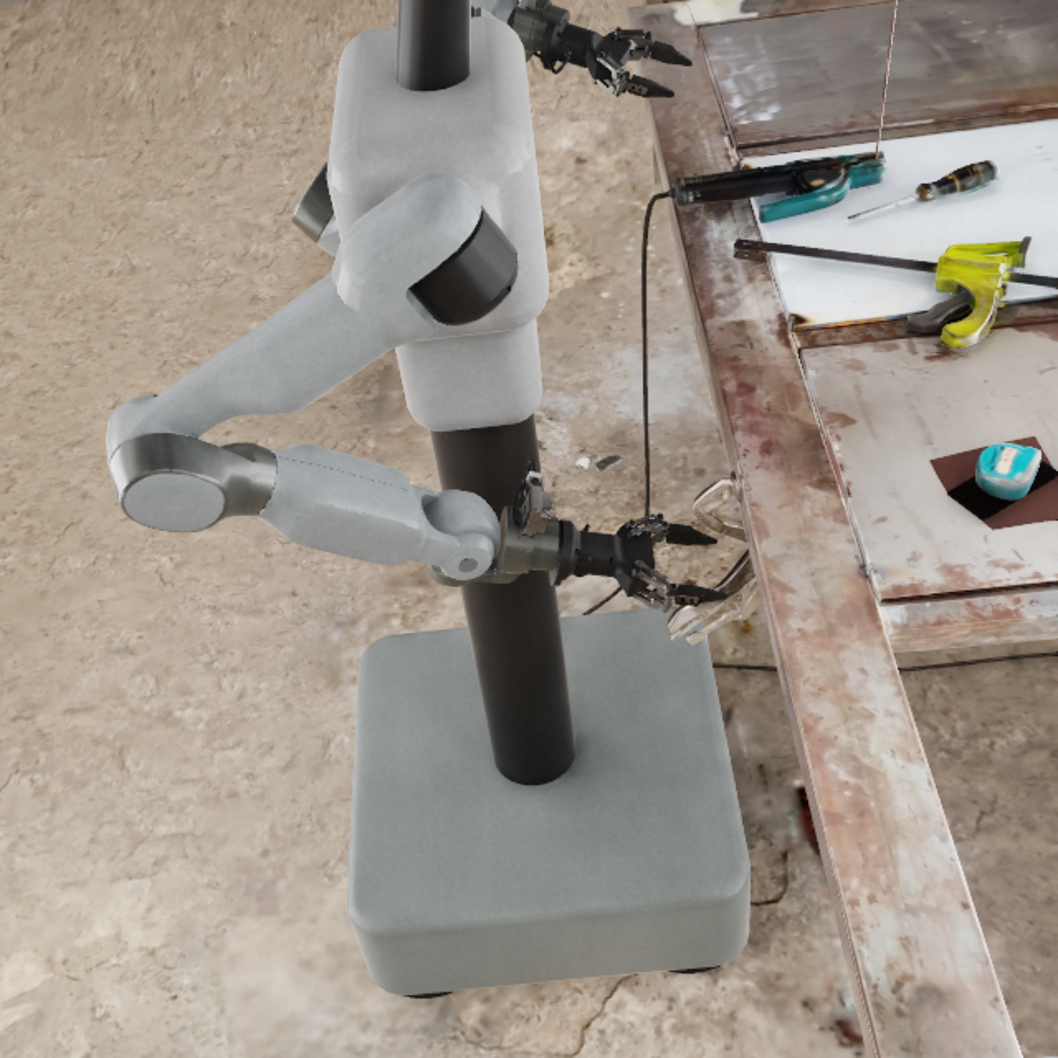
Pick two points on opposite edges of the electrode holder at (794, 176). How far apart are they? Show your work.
Real span ~ 28.1 cm
Edges: (678, 206), (885, 176)
Apparent span = sqrt((885 - 678)**2 + (206 - 176)**2) = 209 px
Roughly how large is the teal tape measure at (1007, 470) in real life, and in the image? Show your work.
Real span ~ 5.7 cm
Edges: (977, 465), (1034, 476)
Apparent span = sqrt((1034 - 977)**2 + (476 - 465)**2) = 58 px
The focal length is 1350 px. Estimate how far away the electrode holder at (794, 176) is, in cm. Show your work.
Depth = focal length * real span / apparent span = 1350 * 28.1 / 209 = 181.5 cm
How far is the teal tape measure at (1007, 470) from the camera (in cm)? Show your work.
Depth = focal length * real span / apparent span = 1350 * 5.7 / 58 = 132.7 cm
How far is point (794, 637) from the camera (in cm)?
129.4
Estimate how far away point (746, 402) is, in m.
1.551
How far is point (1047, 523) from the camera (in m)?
1.368
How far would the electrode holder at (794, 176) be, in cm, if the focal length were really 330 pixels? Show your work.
Depth = focal length * real span / apparent span = 330 * 28.1 / 209 = 44.4 cm
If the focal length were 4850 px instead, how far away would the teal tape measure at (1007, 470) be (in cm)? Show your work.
Depth = focal length * real span / apparent span = 4850 * 5.7 / 58 = 476.6 cm
